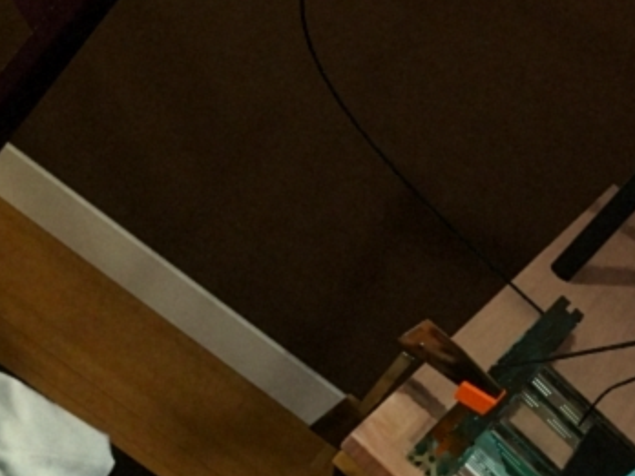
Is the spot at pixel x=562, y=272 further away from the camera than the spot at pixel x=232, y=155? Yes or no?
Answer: No
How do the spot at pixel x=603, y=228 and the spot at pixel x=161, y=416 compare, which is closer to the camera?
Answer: spot at pixel x=603, y=228
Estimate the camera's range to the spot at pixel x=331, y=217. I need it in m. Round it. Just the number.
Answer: 2.1
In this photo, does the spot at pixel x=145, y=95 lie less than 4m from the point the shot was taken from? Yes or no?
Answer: Yes
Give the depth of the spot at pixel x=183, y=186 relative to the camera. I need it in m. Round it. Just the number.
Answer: 2.2
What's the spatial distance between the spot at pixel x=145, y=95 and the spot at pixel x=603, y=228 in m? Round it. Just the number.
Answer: 0.9
